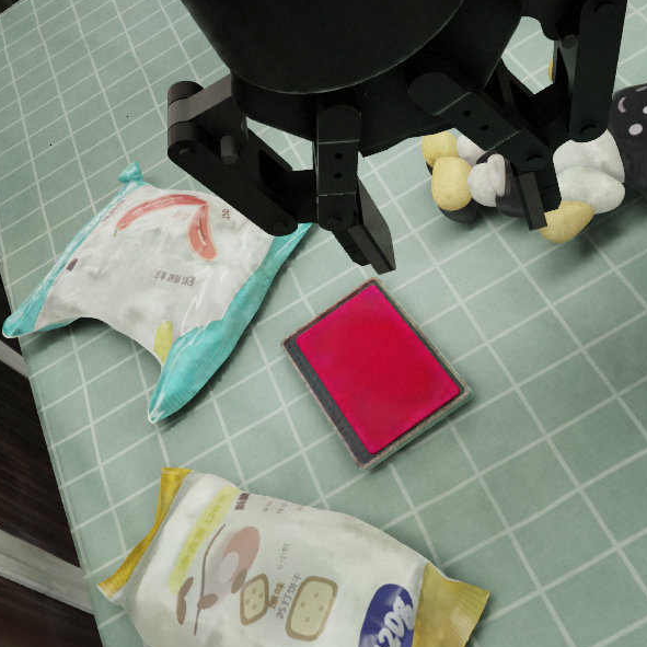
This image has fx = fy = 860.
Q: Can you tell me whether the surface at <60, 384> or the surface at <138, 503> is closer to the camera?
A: the surface at <138, 503>
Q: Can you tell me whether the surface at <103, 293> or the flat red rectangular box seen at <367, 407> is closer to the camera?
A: the flat red rectangular box seen at <367, 407>
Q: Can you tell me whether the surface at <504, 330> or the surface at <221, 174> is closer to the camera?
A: the surface at <221, 174>
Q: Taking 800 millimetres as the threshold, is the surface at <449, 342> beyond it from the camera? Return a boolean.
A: false
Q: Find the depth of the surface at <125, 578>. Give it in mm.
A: approximately 534 millimetres
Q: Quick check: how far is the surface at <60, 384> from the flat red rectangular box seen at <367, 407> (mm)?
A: approximately 274 millimetres
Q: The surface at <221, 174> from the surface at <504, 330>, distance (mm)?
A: approximately 326 millimetres
